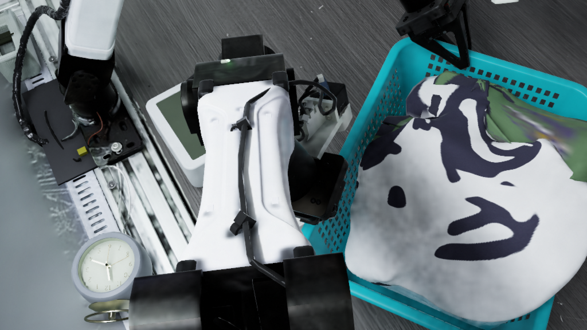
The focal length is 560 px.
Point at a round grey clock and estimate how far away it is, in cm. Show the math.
Position in the image: (104, 257)
Edges: (75, 288), (151, 265)
Apparent size = sqrt((151 - 75)**2 + (288 - 265)**2) = 79 px
Real size ~ 8.9 cm
Distance = focal length * real size / apparent size = 560 * 8.9 / 79 = 63.1 cm
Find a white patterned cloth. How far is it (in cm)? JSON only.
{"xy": [458, 206], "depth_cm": 59.6}
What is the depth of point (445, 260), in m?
0.579
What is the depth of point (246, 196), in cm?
28.5
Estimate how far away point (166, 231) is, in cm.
73.6
